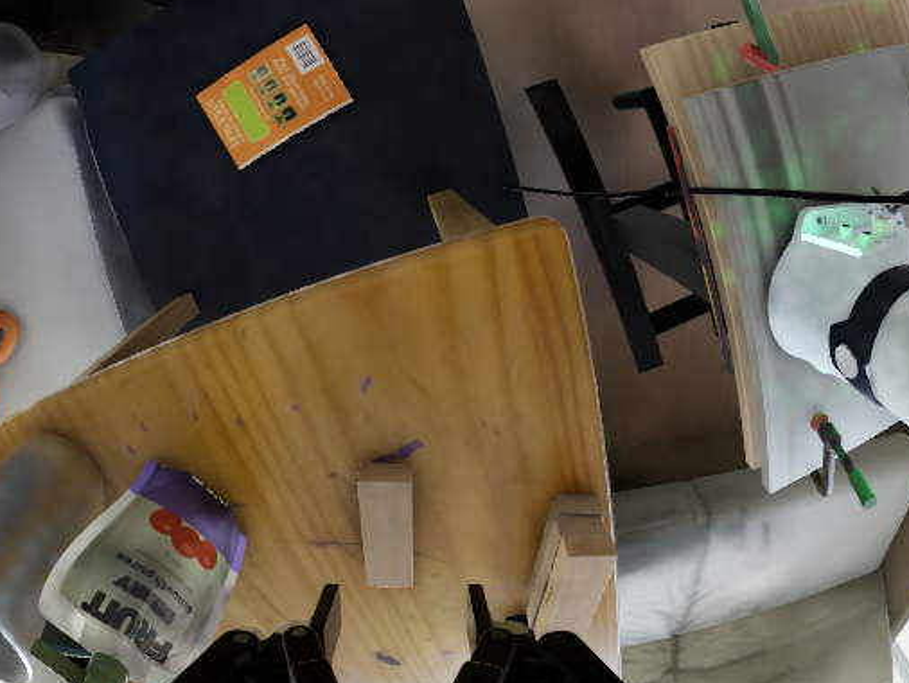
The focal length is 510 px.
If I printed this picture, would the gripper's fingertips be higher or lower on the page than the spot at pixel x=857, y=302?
lower
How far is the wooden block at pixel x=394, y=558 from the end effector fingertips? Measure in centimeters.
5.4 cm
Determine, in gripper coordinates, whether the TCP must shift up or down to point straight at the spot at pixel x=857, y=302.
up
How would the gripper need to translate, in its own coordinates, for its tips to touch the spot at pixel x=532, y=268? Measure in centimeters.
right 5.3 cm, then up 13.7 cm, then forward 1.3 cm
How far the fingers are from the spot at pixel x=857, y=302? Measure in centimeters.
41.0 cm
